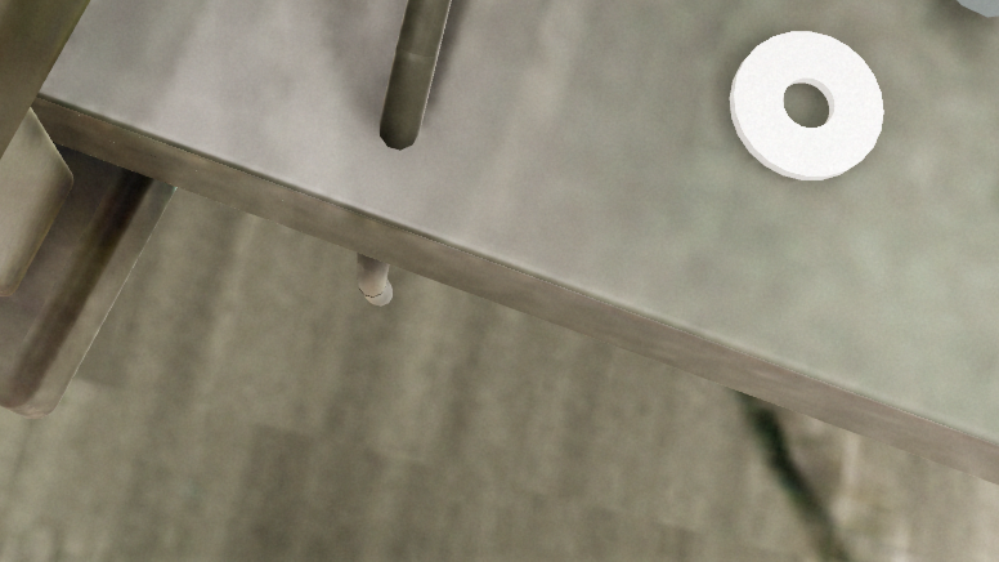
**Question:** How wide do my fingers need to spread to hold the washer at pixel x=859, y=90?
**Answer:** 1.9 cm

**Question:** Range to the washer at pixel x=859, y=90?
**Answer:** 19.3 cm

